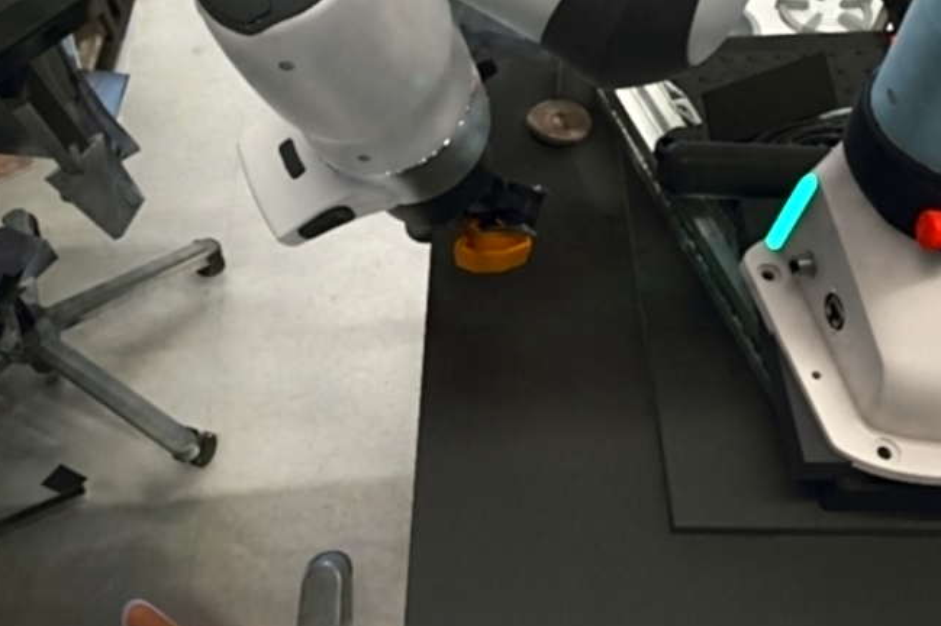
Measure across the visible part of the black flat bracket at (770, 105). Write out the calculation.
Real size ~ 4.6 cm
Endpoints: (759, 73), (777, 125)
Apparent size = sqrt((777 - 759)**2 + (125 - 73)**2) = 55 px
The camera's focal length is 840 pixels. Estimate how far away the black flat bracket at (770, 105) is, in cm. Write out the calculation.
Depth = focal length * real size / apparent size = 840 * 4.6 / 55 = 70.3 cm
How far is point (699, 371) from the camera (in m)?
0.59
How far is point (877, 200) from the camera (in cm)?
45.9
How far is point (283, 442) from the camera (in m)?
1.36
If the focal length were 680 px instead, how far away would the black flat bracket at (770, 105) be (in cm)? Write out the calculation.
Depth = focal length * real size / apparent size = 680 * 4.6 / 55 = 56.9 cm
